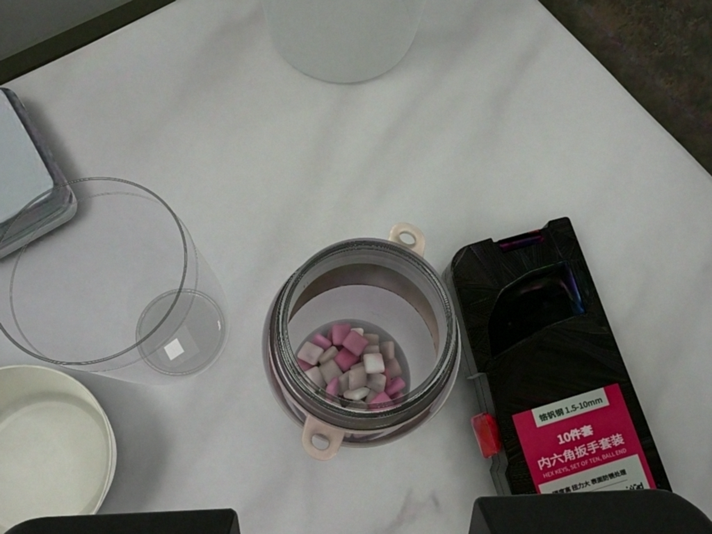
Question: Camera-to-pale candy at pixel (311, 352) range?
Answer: Roughly 363 mm.

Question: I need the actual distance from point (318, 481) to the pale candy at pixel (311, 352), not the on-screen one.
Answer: Roughly 83 mm.

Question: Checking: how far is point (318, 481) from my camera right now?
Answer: Roughly 356 mm.

